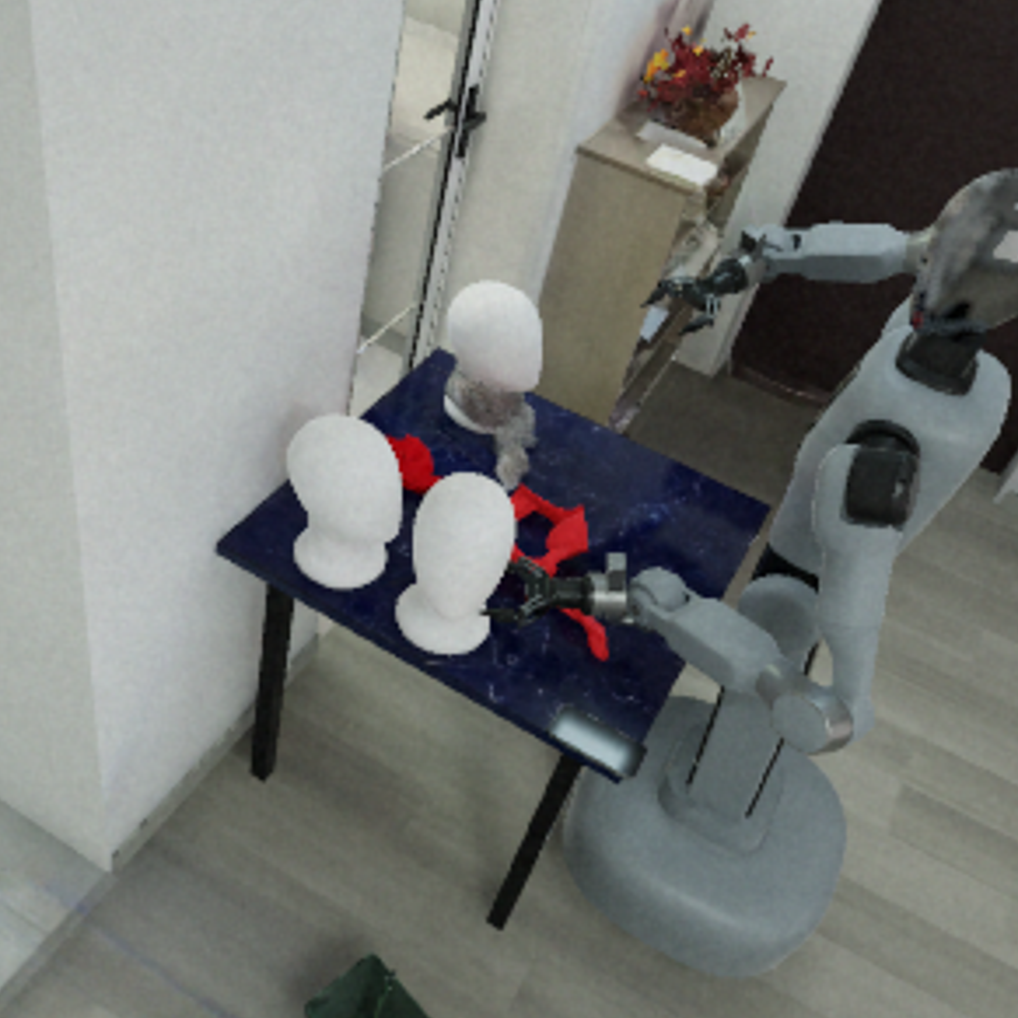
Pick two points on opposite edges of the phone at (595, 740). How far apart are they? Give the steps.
Physical size: about 15.6 cm
Opposite edges: (553, 717), (640, 765)
Size in pixels = sqrt((640 - 553)^2 + (765 - 717)^2) = 99 px
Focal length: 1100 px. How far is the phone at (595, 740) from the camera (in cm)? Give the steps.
Distance = focal length * physical size / size in pixels = 1100 * 15.6 / 99 = 173.3 cm
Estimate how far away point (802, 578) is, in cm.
182.7
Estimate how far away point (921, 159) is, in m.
3.341
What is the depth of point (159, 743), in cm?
220.6
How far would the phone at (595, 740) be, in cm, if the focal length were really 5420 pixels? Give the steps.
Distance = focal length * physical size / size in pixels = 5420 * 15.6 / 99 = 854.1 cm
